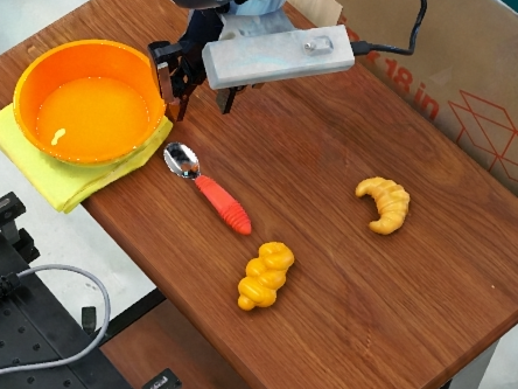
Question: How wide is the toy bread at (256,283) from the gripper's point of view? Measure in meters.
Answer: 0.04 m

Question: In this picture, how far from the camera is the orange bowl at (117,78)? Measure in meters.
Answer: 1.34 m from the camera.

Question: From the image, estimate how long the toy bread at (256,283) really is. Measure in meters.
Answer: I'd say 0.08 m.

